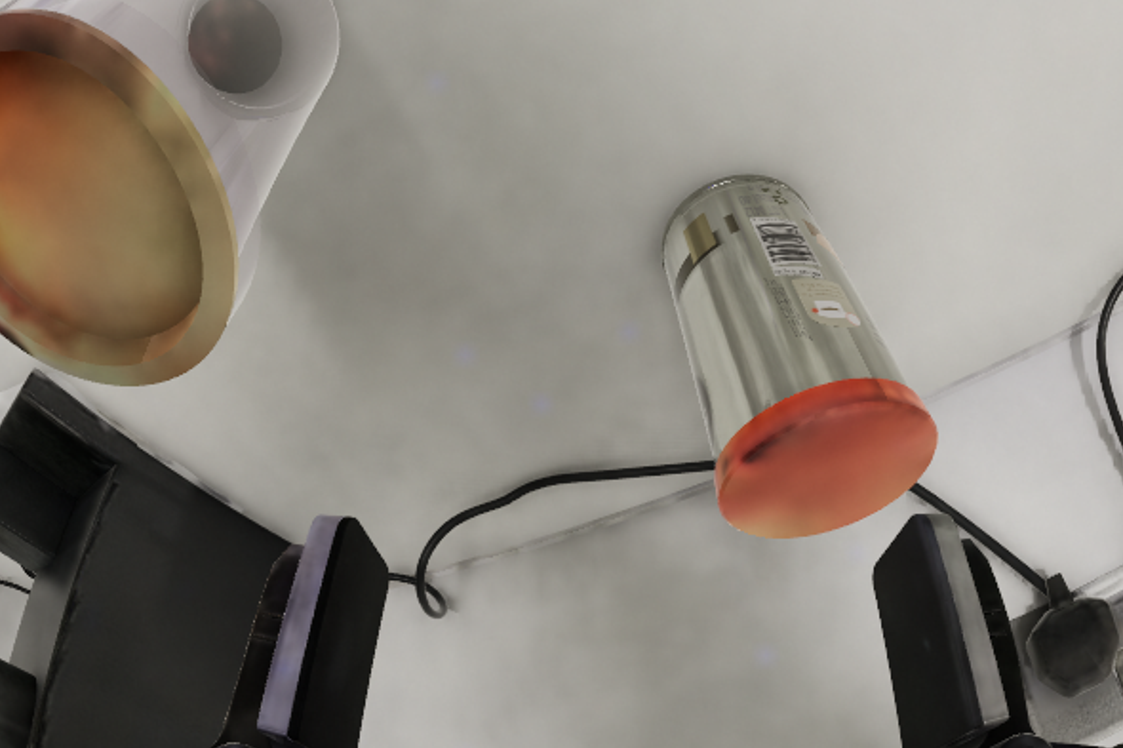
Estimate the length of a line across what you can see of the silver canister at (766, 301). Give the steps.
Physical size ≈ 6.6 cm
Opposite edges: (683, 334), (844, 271)
Apparent size = √((844 - 683)² + (334 - 271)²) = 173 px
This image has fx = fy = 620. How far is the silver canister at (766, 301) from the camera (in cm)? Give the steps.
Distance from the camera = focal length × physical size / apparent size = 620 × 6.6 / 173 = 23.7 cm
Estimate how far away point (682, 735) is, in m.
0.324
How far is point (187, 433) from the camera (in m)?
0.346
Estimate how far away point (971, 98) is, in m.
0.236
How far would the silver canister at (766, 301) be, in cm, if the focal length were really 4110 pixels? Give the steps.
Distance from the camera = focal length × physical size / apparent size = 4110 × 6.6 / 173 = 156.8 cm
